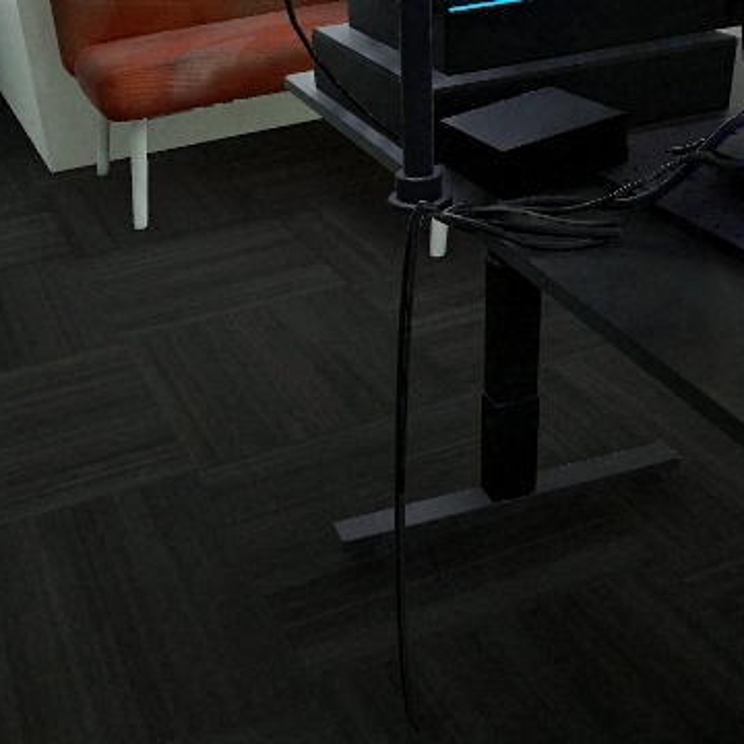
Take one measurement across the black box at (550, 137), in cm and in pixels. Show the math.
Real span ≈ 17.3 cm
Edges: (448, 169), (625, 114)
Span in pixels = √((625 - 448)² + (169 - 114)²) = 185 px
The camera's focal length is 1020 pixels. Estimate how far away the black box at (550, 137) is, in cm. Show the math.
Depth = focal length × real span / span in pixels = 1020 × 17.3 / 185 = 95.4 cm
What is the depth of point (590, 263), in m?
0.808
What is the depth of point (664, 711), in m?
1.400
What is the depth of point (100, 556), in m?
1.794
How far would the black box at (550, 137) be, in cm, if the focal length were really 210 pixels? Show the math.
Depth = focal length × real span / span in pixels = 210 × 17.3 / 185 = 19.6 cm
